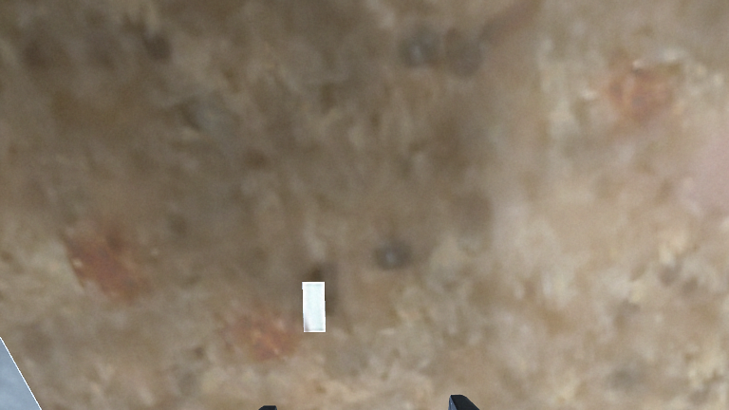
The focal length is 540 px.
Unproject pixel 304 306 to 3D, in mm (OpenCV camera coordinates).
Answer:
(-16, 27, 143)

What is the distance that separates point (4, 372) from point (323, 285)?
1226 mm

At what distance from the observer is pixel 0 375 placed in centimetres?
109.0

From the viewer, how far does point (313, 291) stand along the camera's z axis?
0.465 ft

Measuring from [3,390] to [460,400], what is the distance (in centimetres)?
129.7

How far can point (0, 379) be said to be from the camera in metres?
1.09

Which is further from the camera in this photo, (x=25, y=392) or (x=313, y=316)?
(x=25, y=392)

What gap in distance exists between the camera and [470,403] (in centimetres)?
10.1

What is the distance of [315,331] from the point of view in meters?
0.15

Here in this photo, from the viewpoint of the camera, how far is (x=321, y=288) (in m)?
0.14

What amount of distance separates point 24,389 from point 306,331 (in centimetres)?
122.1

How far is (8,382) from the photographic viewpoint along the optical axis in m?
1.10

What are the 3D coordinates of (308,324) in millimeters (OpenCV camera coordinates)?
(-15, 32, 145)

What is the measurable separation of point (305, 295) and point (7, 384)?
1.24 metres

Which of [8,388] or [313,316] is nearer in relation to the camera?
[313,316]

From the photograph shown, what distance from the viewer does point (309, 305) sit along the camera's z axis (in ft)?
0.47

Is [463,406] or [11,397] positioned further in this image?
[11,397]
